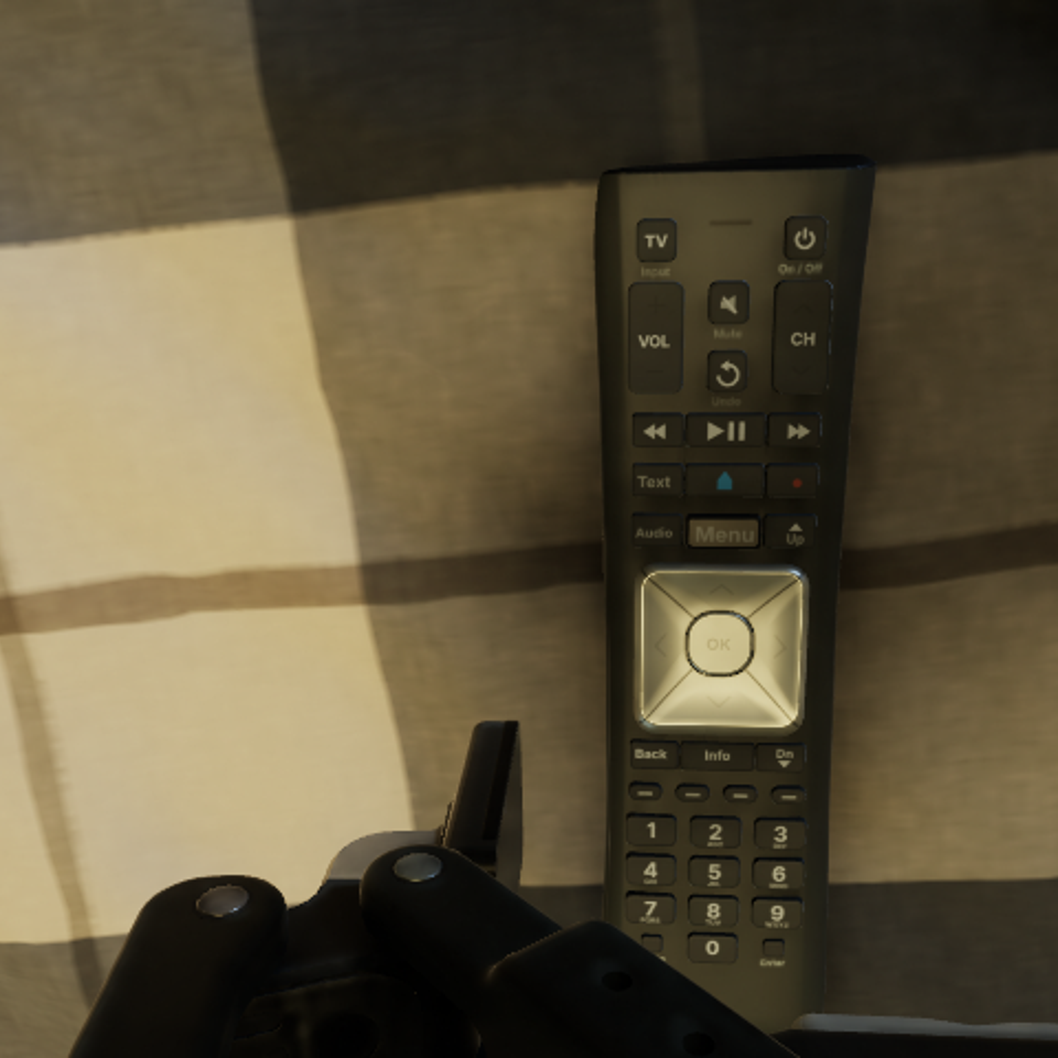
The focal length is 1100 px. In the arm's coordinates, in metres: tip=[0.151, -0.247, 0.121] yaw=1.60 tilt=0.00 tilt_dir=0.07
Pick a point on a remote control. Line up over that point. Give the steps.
Remote control: pixel (679, 329)
Spot straight below the gripper: (763, 627)
Error right in the image ≈ -0.018 m
Error up in the image ≈ 0.059 m
Image right, in the arm's axes = (cos(yaw), sin(yaw)) = (cos(1.60), sin(1.60)) = (-0.029, 1.000)
Image up, in the arm's axes = (-sin(yaw), cos(yaw)) = (-1.000, -0.029)
Move = error right · image right + error up · image up = -0.018 · (-0.029, 1.000) + 0.059 · (-1.000, -0.029) = (-0.058, -0.020) m
Goal = tip + move = (0.151, -0.247) + (-0.058, -0.020) = (0.093, -0.267) m
Length of the move = √((-0.058)² + (-0.020)²) = 0.061 m
Lined up before the move (within 0.02 m)? 0.061 ≥ 0.02, so no
